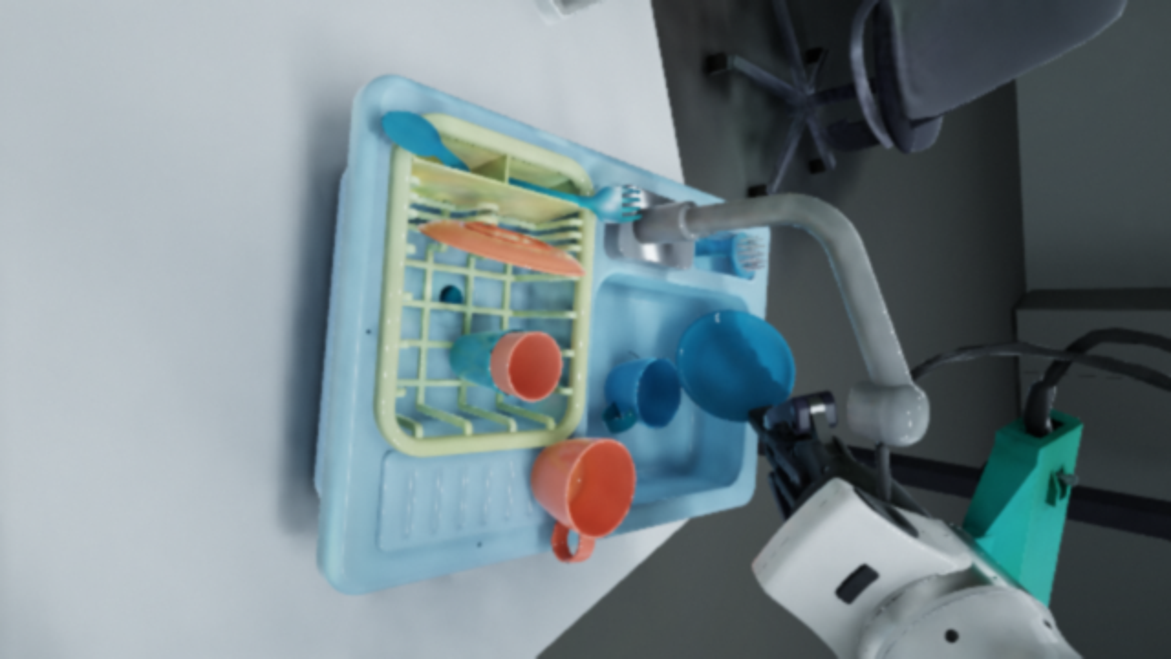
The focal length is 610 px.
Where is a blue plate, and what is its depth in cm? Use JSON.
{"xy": [734, 343], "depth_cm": 51.9}
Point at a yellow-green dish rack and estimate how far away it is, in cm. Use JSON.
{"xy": [489, 152], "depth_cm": 35.3}
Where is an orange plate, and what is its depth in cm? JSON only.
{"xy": [531, 255], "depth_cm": 31.6}
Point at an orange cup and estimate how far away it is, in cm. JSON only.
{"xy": [527, 374], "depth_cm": 38.2}
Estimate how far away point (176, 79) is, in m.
0.329
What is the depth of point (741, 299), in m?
0.539
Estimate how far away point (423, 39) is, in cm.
42.6
